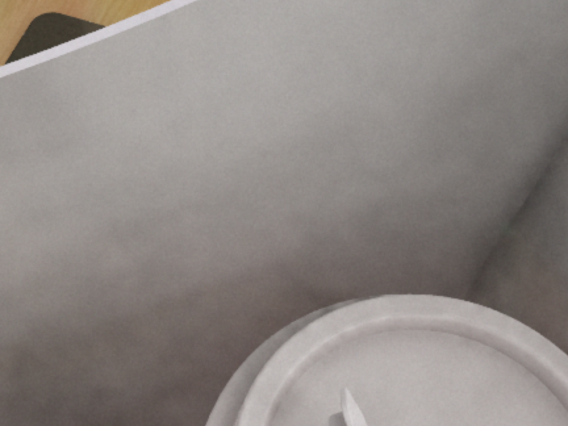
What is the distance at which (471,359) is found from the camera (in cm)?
21.6

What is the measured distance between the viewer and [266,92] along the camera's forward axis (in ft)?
0.54

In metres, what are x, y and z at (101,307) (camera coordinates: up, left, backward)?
(-0.021, 0.041, -0.232)

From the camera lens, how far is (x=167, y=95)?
14.9cm

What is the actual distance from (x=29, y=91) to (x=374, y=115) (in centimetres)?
7.9

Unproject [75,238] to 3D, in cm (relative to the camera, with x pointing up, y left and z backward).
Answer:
(-0.5, 3.8, -18.6)

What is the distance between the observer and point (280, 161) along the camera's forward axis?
0.633ft

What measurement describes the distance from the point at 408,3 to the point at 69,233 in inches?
2.76

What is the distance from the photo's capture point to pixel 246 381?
0.22 m

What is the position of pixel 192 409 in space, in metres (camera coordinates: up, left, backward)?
(-0.062, 0.029, -0.323)

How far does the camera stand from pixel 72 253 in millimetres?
192

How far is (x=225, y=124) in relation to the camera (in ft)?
0.55

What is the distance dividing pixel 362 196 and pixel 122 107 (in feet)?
0.29

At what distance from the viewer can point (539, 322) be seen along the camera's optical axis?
0.25 m

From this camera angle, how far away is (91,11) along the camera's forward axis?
52.6 centimetres
